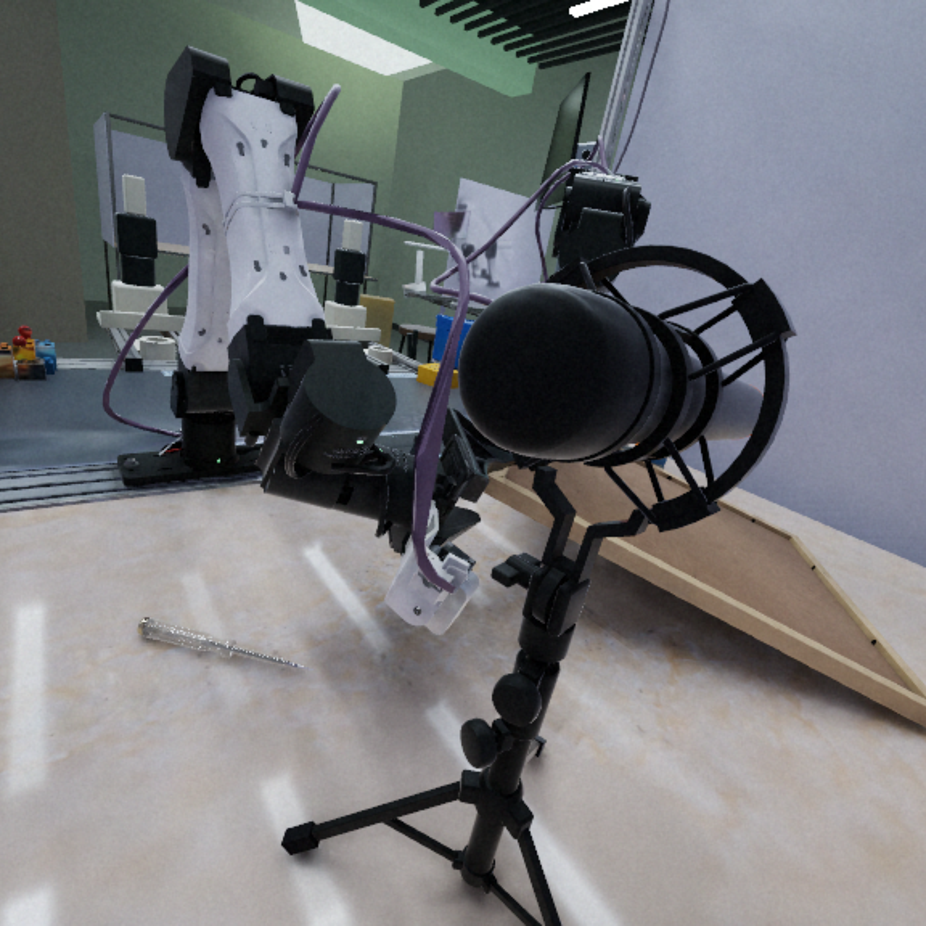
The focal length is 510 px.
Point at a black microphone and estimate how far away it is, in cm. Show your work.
Location: (557, 357)
Edges: (548, 459), (582, 289)
Size in the image = √((582 − 548)² + (459 − 289)²) = 173 px
True size ≈ 4.2 cm
Depth = focal length × true size ÷ size in the image = 510 × 4.2 ÷ 173 = 12.4 cm
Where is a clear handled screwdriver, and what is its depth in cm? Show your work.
Location: (166, 629)
Edges: (138, 624), (313, 669)
Size in the image = √((313 − 138)² + (669 − 624)²) = 181 px
True size ≈ 13.7 cm
Depth = focal length × true size ÷ size in the image = 510 × 13.7 ÷ 181 = 38.6 cm
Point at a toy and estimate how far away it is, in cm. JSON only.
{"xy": [31, 360], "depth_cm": 85.3}
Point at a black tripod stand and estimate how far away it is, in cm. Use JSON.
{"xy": [505, 793], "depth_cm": 23.3}
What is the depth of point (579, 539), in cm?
45.4
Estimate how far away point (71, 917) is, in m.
0.231
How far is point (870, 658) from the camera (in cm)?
47.8
